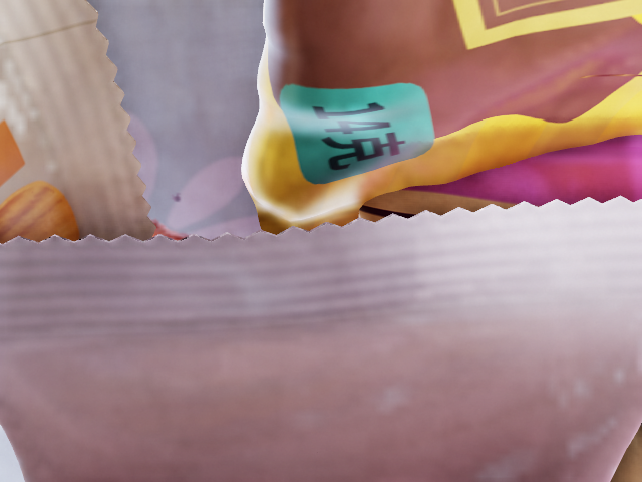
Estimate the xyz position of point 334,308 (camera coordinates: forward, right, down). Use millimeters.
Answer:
(74, 1, 7)

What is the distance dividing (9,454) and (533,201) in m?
0.151

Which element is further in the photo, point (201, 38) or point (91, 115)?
point (201, 38)

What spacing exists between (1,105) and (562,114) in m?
0.057

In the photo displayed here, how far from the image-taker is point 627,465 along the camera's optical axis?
8.9cm

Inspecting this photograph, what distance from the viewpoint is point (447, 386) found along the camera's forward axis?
7.4 centimetres

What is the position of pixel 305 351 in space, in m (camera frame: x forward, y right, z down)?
(0.074, -0.002, 0.011)

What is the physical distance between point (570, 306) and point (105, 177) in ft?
0.163

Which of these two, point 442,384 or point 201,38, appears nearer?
point 442,384

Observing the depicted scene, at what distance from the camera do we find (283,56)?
6.6 cm

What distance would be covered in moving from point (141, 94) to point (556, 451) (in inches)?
2.93

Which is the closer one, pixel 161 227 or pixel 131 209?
pixel 131 209

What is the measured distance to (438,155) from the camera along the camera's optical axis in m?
0.085

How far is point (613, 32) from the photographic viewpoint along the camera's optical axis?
0.061m

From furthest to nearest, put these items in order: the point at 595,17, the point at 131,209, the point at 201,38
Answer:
the point at 201,38 > the point at 131,209 > the point at 595,17

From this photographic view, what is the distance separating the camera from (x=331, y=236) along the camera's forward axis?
0.228 feet

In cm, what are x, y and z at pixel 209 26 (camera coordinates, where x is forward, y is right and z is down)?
(10.3, -1.5, -2.9)

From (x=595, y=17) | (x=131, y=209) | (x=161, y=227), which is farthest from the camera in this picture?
(x=161, y=227)

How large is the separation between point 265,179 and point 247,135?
3.3 centimetres

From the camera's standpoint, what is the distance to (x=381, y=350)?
74 mm

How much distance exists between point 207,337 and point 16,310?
0.018m

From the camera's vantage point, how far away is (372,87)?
0.066 meters

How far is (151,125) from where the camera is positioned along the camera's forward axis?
0.377 feet
